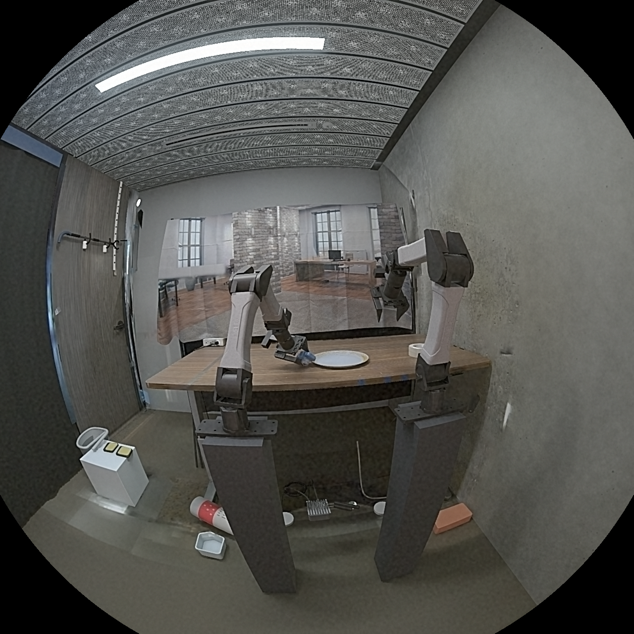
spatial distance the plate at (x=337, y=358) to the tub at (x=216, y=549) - 45.8 inches.
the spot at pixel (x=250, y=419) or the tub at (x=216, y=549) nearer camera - The spot at pixel (x=250, y=419).
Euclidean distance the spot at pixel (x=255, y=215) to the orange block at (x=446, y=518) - 80.2 inches.
